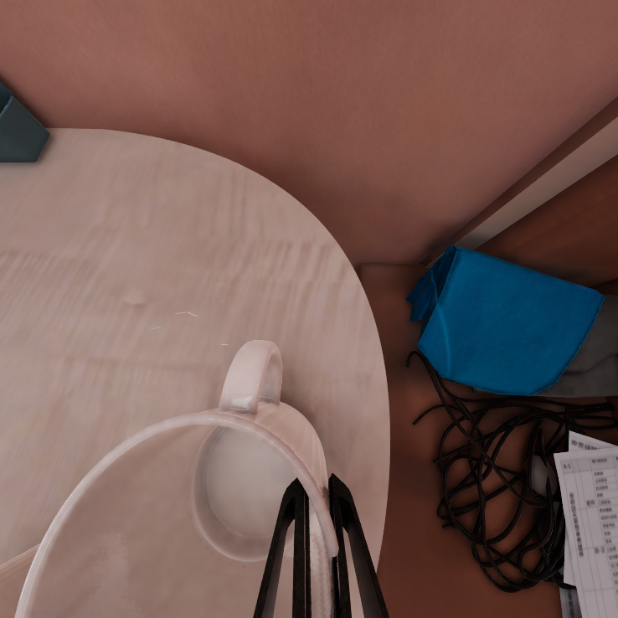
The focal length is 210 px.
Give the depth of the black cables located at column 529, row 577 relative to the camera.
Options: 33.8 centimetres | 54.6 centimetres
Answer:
33.8 centimetres
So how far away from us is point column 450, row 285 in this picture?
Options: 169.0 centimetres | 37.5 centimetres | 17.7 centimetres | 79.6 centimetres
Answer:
37.5 centimetres
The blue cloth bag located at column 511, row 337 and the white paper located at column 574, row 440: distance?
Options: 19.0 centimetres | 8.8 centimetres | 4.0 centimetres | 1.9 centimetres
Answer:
19.0 centimetres
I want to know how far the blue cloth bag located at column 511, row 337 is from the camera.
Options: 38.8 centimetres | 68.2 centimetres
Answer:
38.8 centimetres
